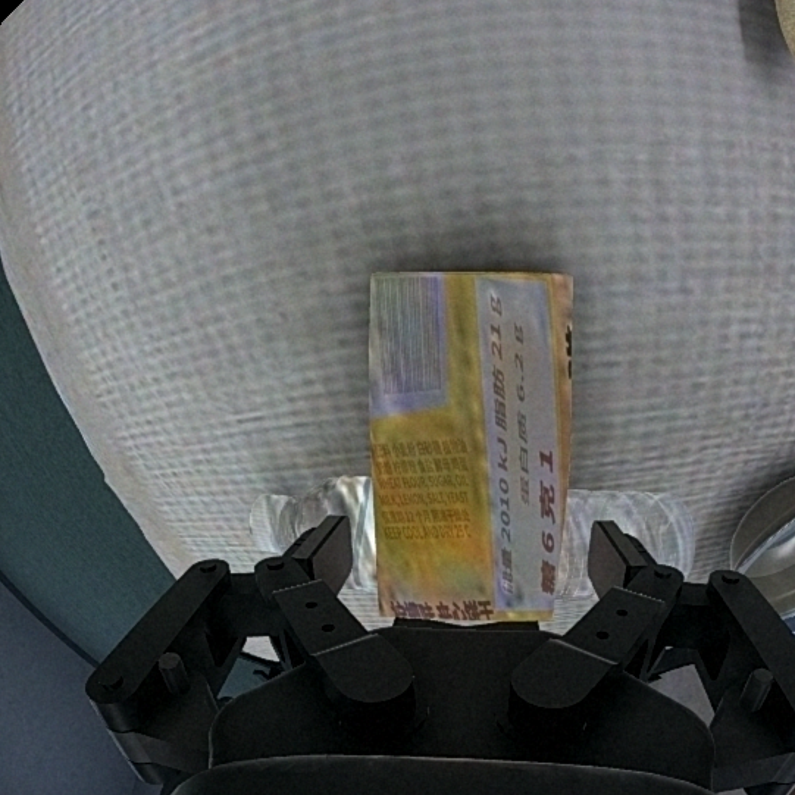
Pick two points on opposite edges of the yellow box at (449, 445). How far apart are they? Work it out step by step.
Real size ~ 7.1 cm
Opposite edges: (370, 445), (570, 447)
Apparent size = sqrt((570 - 370)**2 + (447 - 445)**2) = 200 px
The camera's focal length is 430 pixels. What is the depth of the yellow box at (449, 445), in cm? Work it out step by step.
Depth = focal length * real size / apparent size = 430 * 7.1 / 200 = 15.3 cm
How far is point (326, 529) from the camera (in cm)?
12.9
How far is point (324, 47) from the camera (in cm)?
10.5
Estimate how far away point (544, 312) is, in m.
0.140
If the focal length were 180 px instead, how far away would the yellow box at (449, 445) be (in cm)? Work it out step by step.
Depth = focal length * real size / apparent size = 180 * 7.1 / 200 = 6.4 cm
